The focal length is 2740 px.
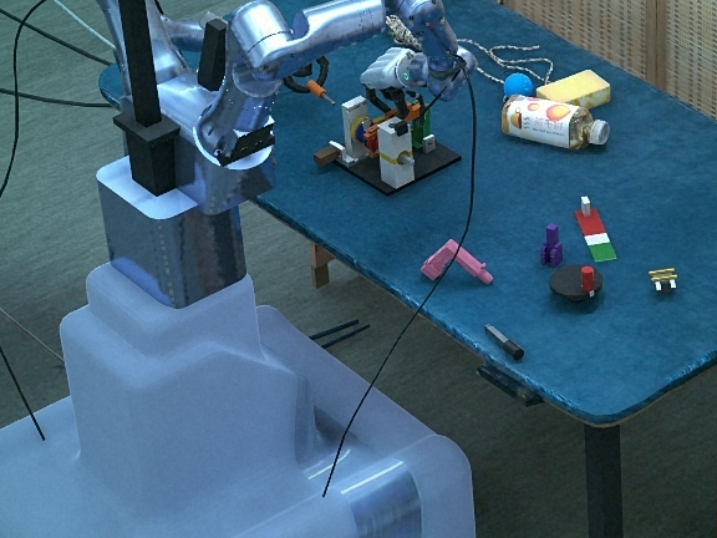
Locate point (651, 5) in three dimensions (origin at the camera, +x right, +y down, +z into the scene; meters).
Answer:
(0.549, -0.493, 5.122)

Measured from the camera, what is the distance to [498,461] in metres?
5.056

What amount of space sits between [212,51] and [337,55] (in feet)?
2.444

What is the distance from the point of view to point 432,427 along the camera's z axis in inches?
202.94

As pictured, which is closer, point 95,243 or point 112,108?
point 95,243

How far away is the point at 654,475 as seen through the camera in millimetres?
4987

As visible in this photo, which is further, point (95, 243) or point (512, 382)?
point (95, 243)

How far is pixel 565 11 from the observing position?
538.7cm

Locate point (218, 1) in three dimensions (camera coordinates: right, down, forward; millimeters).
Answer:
(-336, -640, 6580)

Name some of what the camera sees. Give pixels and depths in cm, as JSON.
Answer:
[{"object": "handwheel", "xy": [568, 280], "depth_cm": 423.6}, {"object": "striped rectangular plate", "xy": [598, 238], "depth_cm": 438.2}, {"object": "purple pronged block", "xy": [555, 254], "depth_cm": 431.8}, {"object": "post", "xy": [352, 110], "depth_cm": 456.1}, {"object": "pink angled bar", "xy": [438, 262], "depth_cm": 430.6}]

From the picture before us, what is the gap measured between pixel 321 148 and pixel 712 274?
30.05 inches

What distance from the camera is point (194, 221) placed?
4216 millimetres

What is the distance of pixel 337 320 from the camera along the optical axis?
17.923 ft

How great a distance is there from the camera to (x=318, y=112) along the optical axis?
4.775 meters

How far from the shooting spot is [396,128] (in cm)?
447.7

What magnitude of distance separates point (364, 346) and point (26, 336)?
68.6 cm

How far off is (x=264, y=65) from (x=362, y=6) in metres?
0.188
